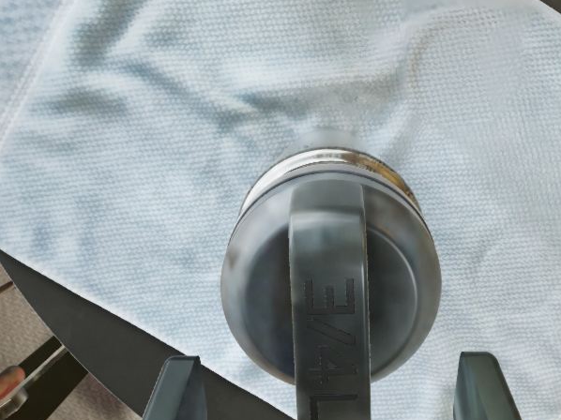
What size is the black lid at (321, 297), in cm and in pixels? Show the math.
Physical size ≈ 7.5 cm
Endpoints: (278, 379), (385, 178)
Size in pixels = √((385 − 278)² + (379 − 178)²) = 228 px
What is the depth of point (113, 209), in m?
0.401
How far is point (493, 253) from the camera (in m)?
0.410
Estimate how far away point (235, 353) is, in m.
0.419
